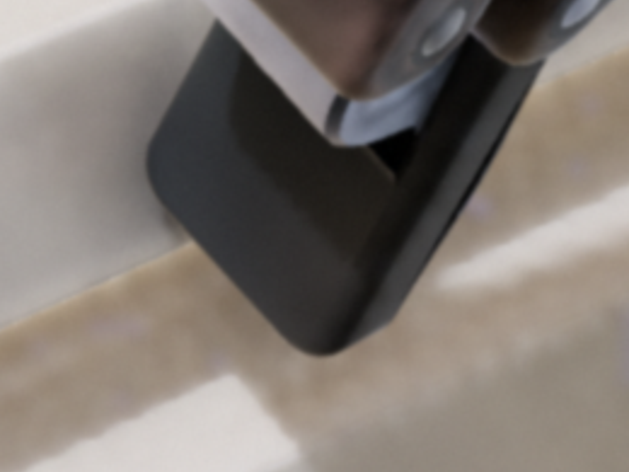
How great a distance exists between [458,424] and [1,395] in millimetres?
46

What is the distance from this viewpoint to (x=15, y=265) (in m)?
0.538

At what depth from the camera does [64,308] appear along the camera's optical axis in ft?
1.819

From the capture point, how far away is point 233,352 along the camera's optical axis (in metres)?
0.571

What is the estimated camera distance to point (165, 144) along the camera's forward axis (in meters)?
0.541

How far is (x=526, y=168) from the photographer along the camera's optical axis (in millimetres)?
592

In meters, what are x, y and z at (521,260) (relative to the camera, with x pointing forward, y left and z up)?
(0.591, -0.016, -0.002)

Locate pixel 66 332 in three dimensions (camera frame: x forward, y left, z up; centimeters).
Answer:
(55.6, 1.9, -0.7)

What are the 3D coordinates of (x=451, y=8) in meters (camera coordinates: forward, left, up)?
(0.488, -0.009, 0.015)

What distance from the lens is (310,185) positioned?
0.532m

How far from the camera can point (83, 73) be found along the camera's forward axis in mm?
537

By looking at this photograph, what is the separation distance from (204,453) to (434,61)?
0.079m

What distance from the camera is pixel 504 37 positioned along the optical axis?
19.85 inches

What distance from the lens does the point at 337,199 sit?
531 mm
